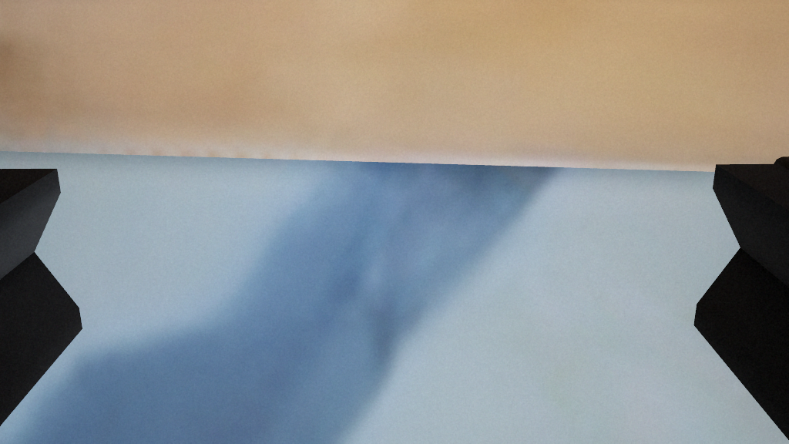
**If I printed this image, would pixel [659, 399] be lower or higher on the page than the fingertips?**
lower

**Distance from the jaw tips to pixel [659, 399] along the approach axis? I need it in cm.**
10

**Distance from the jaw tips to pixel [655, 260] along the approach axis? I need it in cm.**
11

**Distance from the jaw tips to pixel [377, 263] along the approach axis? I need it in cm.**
11

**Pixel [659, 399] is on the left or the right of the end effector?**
right

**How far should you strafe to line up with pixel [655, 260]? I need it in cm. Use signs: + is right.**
+8

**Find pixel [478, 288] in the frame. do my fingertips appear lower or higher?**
higher

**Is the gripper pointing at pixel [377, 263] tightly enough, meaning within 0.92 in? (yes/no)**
no

